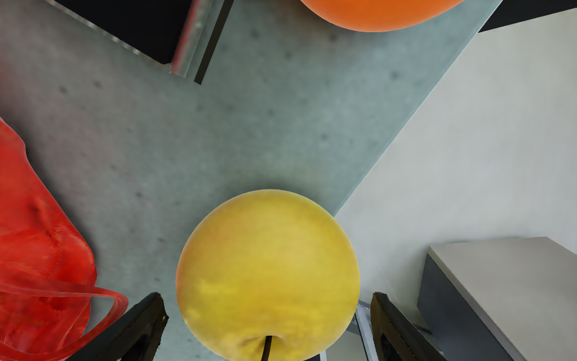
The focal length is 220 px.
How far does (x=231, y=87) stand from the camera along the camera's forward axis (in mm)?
108

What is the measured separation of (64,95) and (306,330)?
0.501 ft

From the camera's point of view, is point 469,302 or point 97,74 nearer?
point 97,74

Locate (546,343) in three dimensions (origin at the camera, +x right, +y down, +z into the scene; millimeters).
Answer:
(776, 488, 670)

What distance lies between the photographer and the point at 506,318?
745 millimetres

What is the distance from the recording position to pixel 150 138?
118 millimetres

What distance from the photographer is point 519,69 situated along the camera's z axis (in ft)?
2.642

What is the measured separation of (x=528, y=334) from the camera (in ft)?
2.281

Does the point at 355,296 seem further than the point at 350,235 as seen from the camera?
No

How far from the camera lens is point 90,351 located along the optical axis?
0.218 feet

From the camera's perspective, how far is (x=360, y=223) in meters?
1.068

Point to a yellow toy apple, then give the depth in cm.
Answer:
[276,251], 7.2 cm

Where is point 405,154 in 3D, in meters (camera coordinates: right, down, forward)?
(0.490, -0.109, 0.931)

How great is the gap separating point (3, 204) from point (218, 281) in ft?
0.380

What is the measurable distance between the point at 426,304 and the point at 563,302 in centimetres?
49.7

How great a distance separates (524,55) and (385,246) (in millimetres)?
910

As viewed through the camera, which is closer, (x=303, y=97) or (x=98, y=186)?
(x=303, y=97)

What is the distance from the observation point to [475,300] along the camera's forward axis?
815 millimetres
